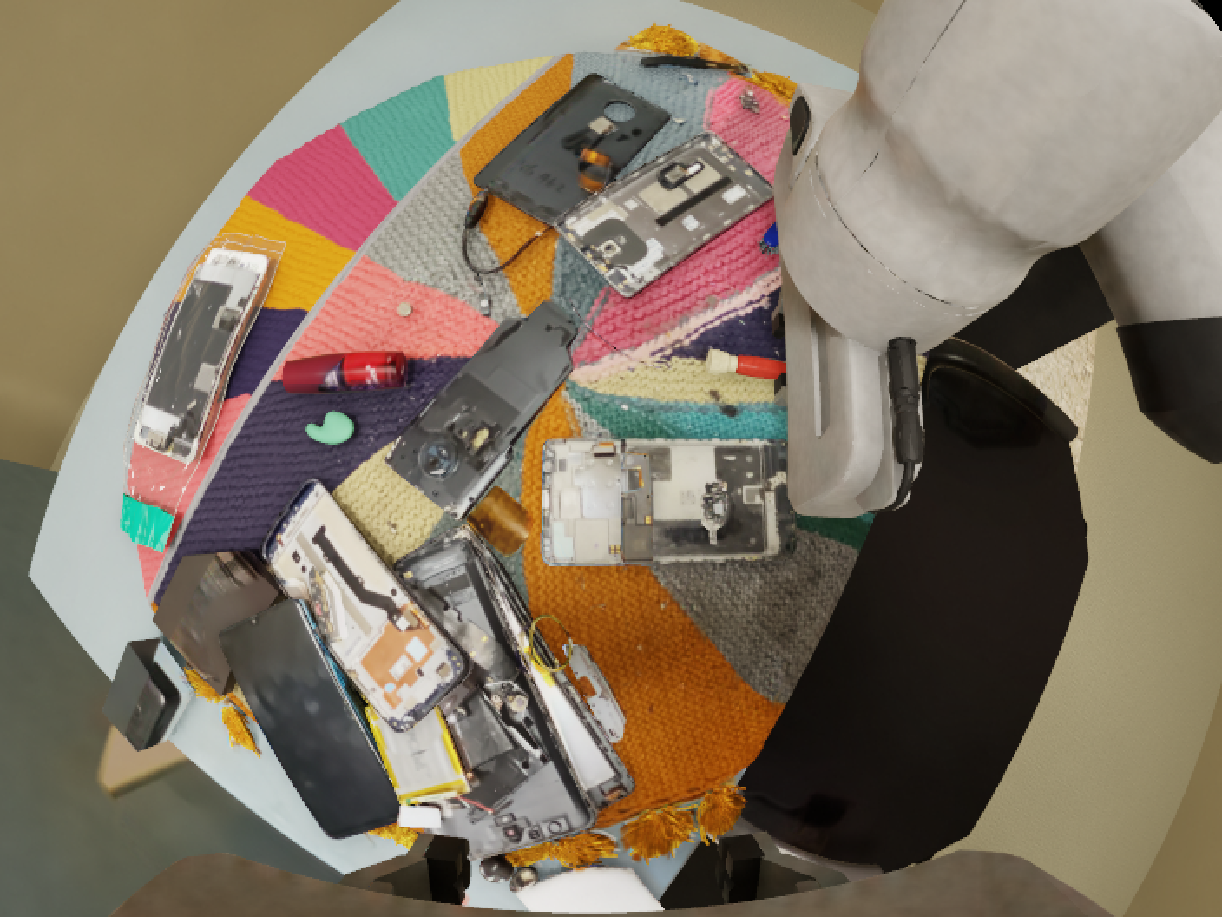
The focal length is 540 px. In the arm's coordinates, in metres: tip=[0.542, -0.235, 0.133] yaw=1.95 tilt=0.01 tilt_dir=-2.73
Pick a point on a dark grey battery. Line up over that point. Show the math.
Dark grey battery: at (473, 730)
Going straight down, the gripper lands at: (592, 717)
Offset right in the picture ≈ -0.069 m
Offset up in the picture ≈ -0.008 m
Picture right, in the arm's axes = (cos(yaw), sin(yaw)) = (cos(1.95), sin(1.95)) = (-0.370, 0.929)
Picture up, in the arm's axes = (-sin(yaw), cos(yaw)) = (-0.929, -0.370)
Move = offset right × picture right + offset up × picture up = -0.069 × (-0.370, 0.929) + (-0.008) × (-0.929, -0.370) = (0.033, -0.061) m
Goal = tip + move = (0.542, -0.235) + (0.033, -0.061) = (0.575, -0.296) m
Distance to move = √(0.033² + (-0.061)²) = 0.069 m
Lined up before the move (within 0.02 m)? 0.069 ≥ 0.02, so no
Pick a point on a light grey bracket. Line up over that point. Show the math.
Light grey bracket: at (597, 690)
Going straight down, the gripper lands at: (592, 717)
Offset right in the picture ≈ 0.004 m
Offset up in the picture ≈ 0.016 m
Picture right, in the arm's axes = (cos(yaw), sin(yaw)) = (cos(1.95), sin(1.95)) = (-0.370, 0.929)
Picture up, in the arm's axes = (-sin(yaw), cos(yaw)) = (-0.929, -0.370)
Move = offset right × picture right + offset up × picture up = 0.004 × (-0.370, 0.929) + 0.016 × (-0.929, -0.370) = (-0.016, -0.002) m
Goal = tip + move = (0.542, -0.235) + (-0.016, -0.002) = (0.526, -0.237) m
Distance to move = √((-0.016)² + (-0.002)²) = 0.016 m
Lined up before the move (within 0.02 m)? 0.016 < 0.02, so yes
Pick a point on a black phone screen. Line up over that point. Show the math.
Black phone screen: at (354, 803)
Going straight down, the gripper lands at: (592, 717)
Offset right in the picture ≈ -0.152 m
Offset up in the picture ≈ -0.070 m
Picture right, in the arm's axes = (cos(yaw), sin(yaw)) = (cos(1.95), sin(1.95)) = (-0.370, 0.929)
Picture up, in the arm's axes = (-sin(yaw), cos(yaw)) = (-0.929, -0.370)
Move = offset right × picture right + offset up × picture up = -0.152 × (-0.370, 0.929) + (-0.070) × (-0.929, -0.370) = (0.121, -0.115) m
Goal = tip + move = (0.542, -0.235) + (0.121, -0.115) = (0.663, -0.350) m
Distance to move = √(0.121² + (-0.115)²) = 0.167 m
Lined up before the move (within 0.02 m)? 0.167 ≥ 0.02, so no
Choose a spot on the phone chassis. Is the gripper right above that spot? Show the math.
Phone chassis: at (757, 492)
Going straight down, the gripper lands at: (592, 717)
Offset right in the picture ≈ 0.100 m
Offset up in the picture ≈ 0.133 m
Picture right, in the arm's axes = (cos(yaw), sin(yaw)) = (cos(1.95), sin(1.95)) = (-0.370, 0.929)
Picture up, in the arm's axes = (-sin(yaw), cos(yaw)) = (-0.929, -0.370)
Move = offset right × picture right + offset up × picture up = 0.100 × (-0.370, 0.929) + 0.133 × (-0.929, -0.370) = (-0.161, 0.044) m
Goal = tip + move = (0.542, -0.235) + (-0.161, 0.044) = (0.381, -0.191) m
Distance to move = √((-0.161)² + 0.044²) = 0.167 m
Lined up (within 0.02 m)? 0.167 ≥ 0.02, so no
